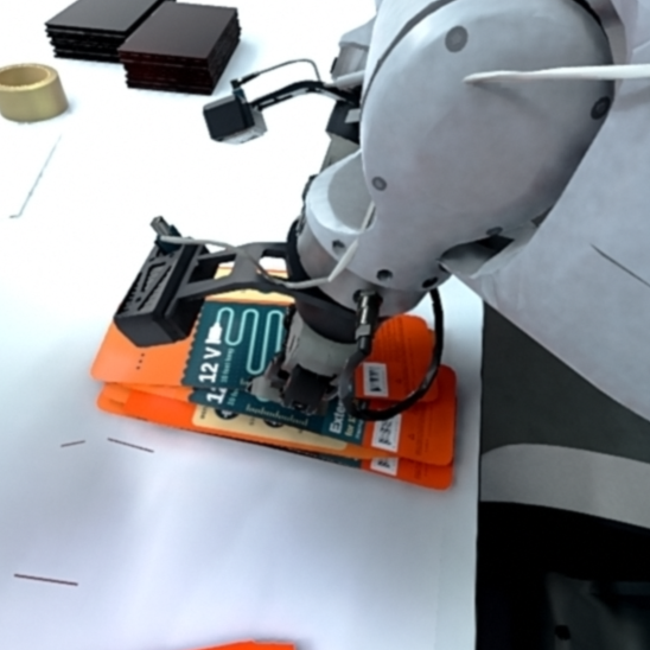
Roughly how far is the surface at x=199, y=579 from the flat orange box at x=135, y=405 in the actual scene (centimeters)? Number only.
15
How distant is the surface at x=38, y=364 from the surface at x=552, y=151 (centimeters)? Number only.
42
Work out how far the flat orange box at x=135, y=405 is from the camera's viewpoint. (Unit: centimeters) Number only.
35
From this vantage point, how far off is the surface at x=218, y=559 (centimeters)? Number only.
29
